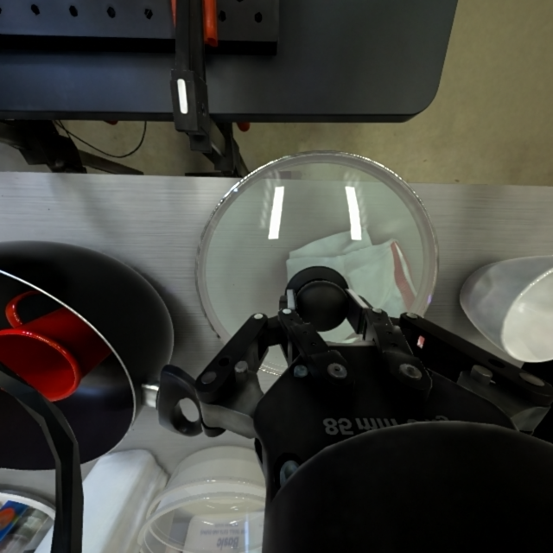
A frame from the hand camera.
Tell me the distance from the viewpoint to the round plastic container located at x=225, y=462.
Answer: 325 millimetres.
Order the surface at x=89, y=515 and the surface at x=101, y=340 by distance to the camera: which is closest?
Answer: The surface at x=101, y=340.
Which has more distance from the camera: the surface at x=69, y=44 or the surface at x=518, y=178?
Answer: The surface at x=518, y=178.
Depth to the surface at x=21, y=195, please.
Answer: 208 millimetres.
